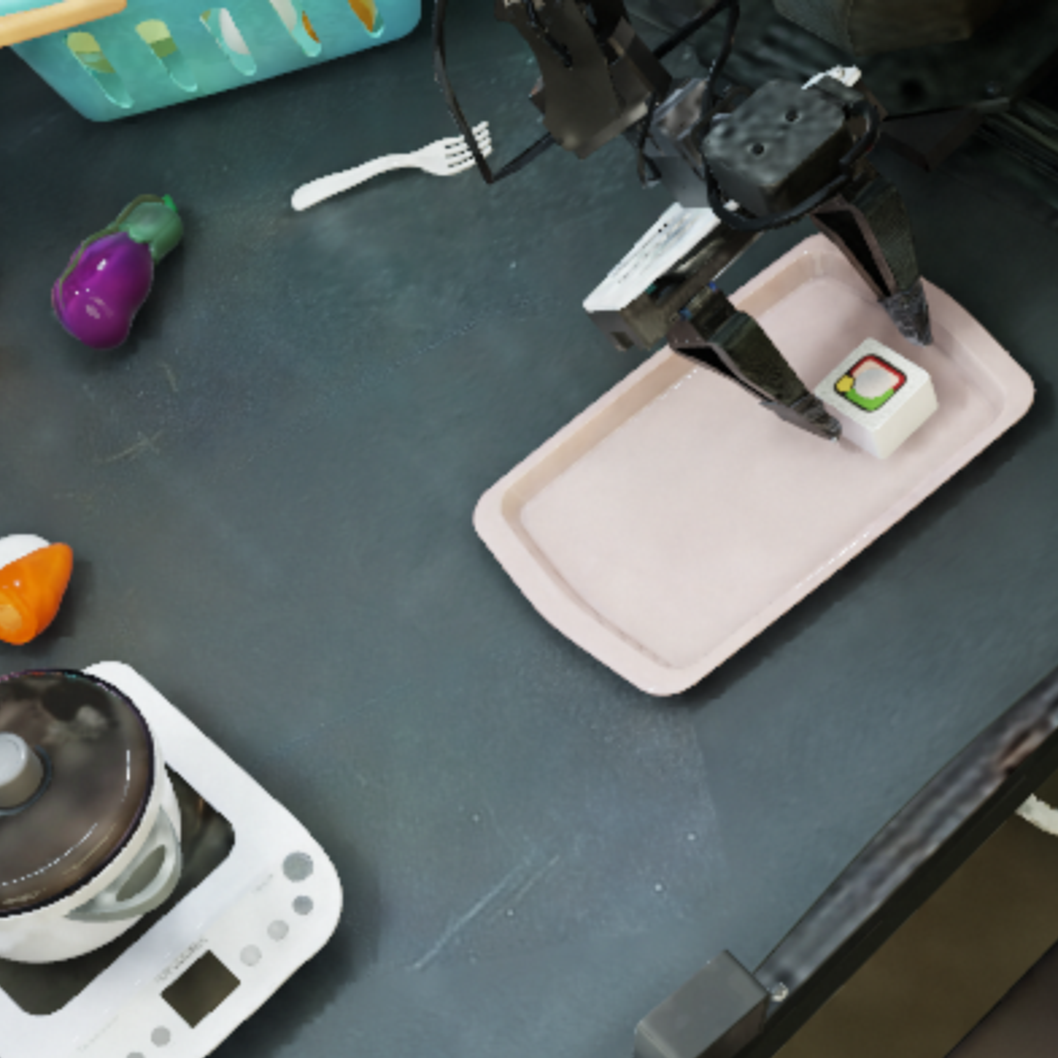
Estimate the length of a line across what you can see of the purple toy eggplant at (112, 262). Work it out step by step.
True span ≈ 3.7 cm
Opposite edges: (80, 245), (150, 283)
Apparent span = √((150 - 80)² + (283 - 245)²) = 80 px
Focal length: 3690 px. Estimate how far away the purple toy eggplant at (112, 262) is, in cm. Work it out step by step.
Depth = focal length × true span / apparent span = 3690 × 3.7 / 80 = 170.7 cm
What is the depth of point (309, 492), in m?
1.67
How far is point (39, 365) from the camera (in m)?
1.75
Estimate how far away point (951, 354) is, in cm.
161.0
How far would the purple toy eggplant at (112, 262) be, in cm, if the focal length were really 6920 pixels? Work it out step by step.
Depth = focal length × true span / apparent span = 6920 × 3.7 / 80 = 320.1 cm
